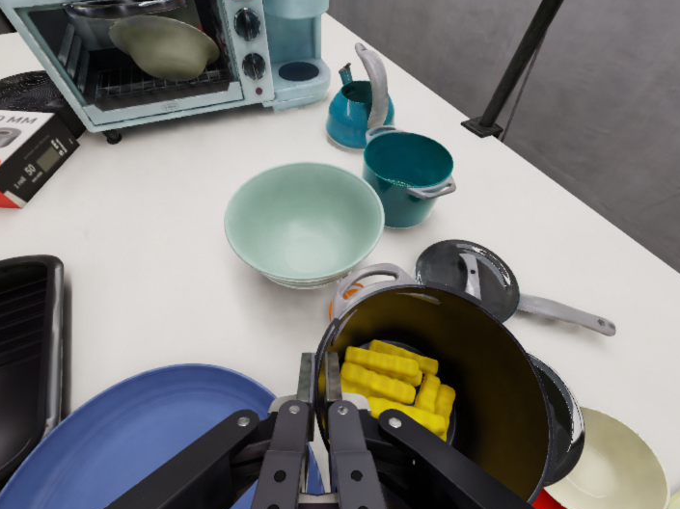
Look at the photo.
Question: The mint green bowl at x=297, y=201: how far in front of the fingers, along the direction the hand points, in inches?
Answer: 10 in

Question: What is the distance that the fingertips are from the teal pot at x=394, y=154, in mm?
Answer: 361 mm

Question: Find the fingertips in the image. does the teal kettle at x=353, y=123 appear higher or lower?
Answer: higher

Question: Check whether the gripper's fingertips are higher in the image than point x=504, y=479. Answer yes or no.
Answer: yes

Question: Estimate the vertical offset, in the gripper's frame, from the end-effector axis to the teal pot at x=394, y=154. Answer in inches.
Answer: 6 in up

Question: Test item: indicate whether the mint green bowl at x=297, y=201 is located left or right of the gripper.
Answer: left

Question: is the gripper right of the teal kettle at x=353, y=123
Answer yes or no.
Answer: no

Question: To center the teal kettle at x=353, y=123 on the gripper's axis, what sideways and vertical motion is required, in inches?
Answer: 2 in to the right and 8 in up

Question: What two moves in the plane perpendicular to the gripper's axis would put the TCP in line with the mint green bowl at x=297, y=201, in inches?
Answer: 1 in to the left and 3 in up

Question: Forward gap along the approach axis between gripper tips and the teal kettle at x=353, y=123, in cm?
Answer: 38 cm

